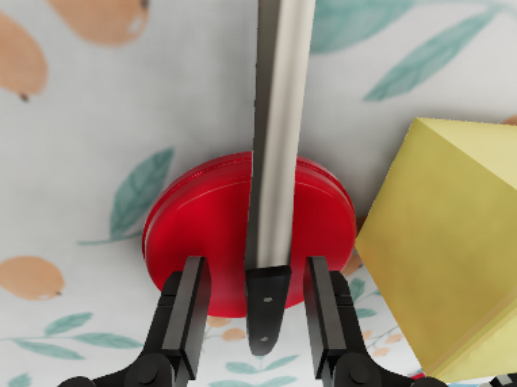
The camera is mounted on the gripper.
[request] How far must the jaws travel forward to reach the level of point (11, 165)? Answer in mm.
[reply] 15 mm
[request] What is the depth gap between the gripper fingertips and point (49, 181), along the approach direction only?
Options: 16 mm | 29 mm | 52 mm
[reply] 16 mm
[request] Does point (196, 52) lie on the left-hand or right-hand side of the gripper?
Options: right | left
[reply] left
[request] Right or left: which way to slide the gripper toward point (11, 165)?
Options: right | left
[reply] left
[request] How far is point (49, 181) displaced sideways from the gripper fingers?
Options: right: 72 mm | left: 72 mm
[reply] left: 72 mm
